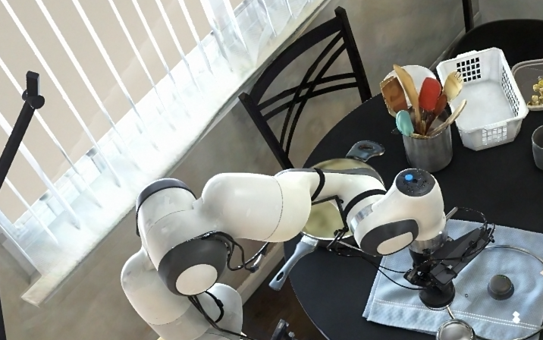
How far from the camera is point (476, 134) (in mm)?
2238

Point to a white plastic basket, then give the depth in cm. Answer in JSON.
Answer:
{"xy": [490, 116], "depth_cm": 235.9}

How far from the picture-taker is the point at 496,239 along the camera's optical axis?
2104mm

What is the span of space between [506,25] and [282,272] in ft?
4.700

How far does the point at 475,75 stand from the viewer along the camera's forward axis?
2.430 metres

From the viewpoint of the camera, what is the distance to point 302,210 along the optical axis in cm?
136.1

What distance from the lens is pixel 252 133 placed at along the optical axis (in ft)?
8.896

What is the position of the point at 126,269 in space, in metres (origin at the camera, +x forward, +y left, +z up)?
(1.365, 0.242, -0.165)

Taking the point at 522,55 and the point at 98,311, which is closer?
the point at 98,311

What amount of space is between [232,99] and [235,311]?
1.047 metres

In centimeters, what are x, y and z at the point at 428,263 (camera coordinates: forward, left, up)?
(161.5, -30.9, -18.5)

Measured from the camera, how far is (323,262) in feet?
7.210

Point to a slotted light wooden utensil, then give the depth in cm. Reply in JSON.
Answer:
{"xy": [454, 86], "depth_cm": 217.4}

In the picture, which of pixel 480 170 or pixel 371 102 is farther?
pixel 371 102

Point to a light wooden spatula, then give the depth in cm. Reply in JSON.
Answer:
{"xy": [409, 90], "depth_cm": 223.3}

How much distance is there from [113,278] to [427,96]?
106.8 centimetres

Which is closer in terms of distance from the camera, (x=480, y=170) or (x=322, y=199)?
(x=322, y=199)

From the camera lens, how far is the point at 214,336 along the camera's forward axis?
152.6cm

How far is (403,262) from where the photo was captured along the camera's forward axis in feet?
6.992

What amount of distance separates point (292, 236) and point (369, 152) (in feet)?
3.168
